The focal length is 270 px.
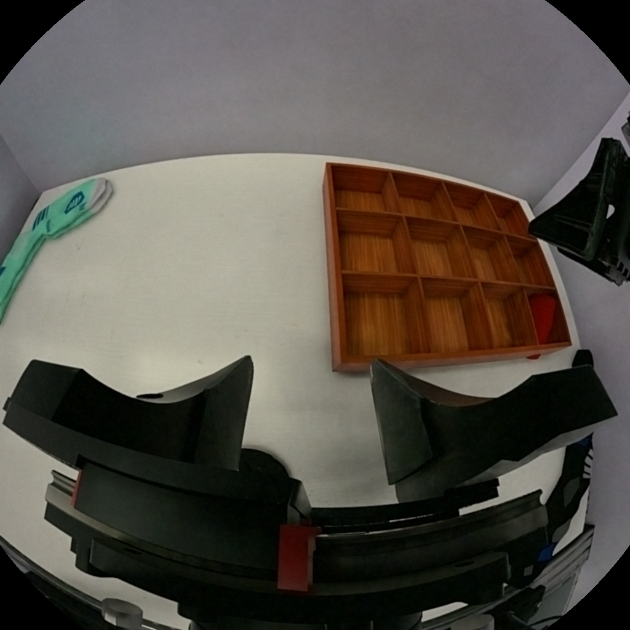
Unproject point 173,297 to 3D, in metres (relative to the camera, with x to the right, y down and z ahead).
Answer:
(-0.165, -0.020, 0.284)

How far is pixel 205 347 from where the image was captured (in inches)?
10.53

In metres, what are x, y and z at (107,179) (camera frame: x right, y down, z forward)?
(-0.380, -0.247, 0.345)

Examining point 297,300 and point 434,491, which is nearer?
point 434,491

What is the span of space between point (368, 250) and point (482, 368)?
0.684 feet

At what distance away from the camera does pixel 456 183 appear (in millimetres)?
335

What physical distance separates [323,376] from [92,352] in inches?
11.10

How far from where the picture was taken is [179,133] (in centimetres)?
33.9

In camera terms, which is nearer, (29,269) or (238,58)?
(238,58)

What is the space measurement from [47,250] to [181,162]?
28.8 cm

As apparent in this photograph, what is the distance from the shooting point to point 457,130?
33.1cm

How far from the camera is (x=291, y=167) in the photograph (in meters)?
0.377

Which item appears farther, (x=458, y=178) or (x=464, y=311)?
(x=458, y=178)

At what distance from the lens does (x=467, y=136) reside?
33.9 centimetres

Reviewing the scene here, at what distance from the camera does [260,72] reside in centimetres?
26.0

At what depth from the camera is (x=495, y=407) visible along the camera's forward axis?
0.140ft

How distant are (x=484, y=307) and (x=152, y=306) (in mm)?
382
